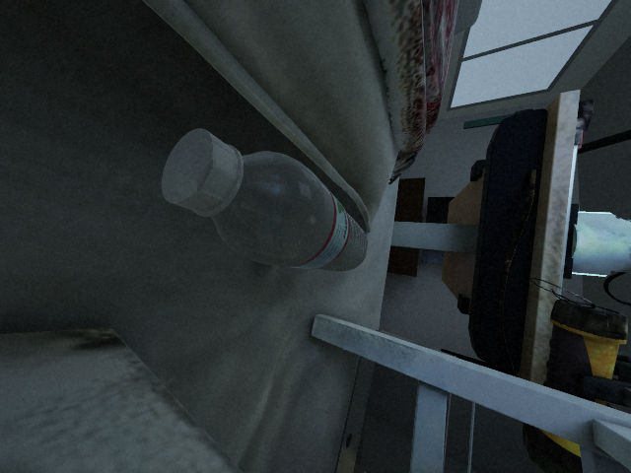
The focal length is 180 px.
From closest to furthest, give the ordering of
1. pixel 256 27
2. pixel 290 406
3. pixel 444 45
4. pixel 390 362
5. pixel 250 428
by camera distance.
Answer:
pixel 256 27 < pixel 444 45 < pixel 250 428 < pixel 390 362 < pixel 290 406

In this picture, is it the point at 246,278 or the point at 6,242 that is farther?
the point at 246,278

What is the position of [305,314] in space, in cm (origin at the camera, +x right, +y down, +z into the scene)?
(-1.4, 10.5, 24.8)

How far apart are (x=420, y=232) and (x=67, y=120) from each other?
64.1cm

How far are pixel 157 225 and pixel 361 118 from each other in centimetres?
11.9

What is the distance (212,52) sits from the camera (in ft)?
0.157

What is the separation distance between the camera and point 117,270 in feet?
0.260

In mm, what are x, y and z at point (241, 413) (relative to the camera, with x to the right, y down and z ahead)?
(-59, 141, 147)

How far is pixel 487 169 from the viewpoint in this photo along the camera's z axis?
1.471 ft

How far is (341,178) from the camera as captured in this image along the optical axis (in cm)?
13.0

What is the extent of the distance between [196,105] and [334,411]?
367 mm

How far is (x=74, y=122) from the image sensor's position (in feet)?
0.238

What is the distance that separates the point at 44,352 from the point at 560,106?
2.327 feet

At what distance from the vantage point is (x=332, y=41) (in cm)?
6.8

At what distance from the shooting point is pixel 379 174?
0.547 feet

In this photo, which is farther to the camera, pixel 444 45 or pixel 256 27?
pixel 444 45

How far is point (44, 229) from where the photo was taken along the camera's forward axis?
0.061 m
